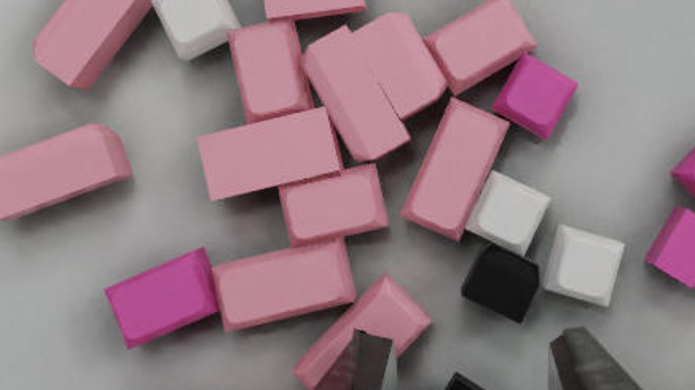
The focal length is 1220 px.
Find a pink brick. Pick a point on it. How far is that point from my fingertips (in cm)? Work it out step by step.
Where the fingertips would meet: at (465, 324), depth: about 14.3 cm
Pink brick: at (359, 99), depth: about 15.2 cm
Ahead = object depth - fingertip depth = 15.2 - 14.3 = 0.9 cm
Right of the fingertips: about -1.3 cm
Down from the fingertips: about -2.6 cm
Straight-line distance = sqrt(ahead^2 + right^2 + down^2) = sqrt(0.9^2 + (-1.3)^2 + (-2.6)^2) = 3.0 cm
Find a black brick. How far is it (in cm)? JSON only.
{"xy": [496, 285], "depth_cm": 15.1}
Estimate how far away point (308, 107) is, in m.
0.15
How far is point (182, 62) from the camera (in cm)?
16.1
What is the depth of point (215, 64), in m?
0.16
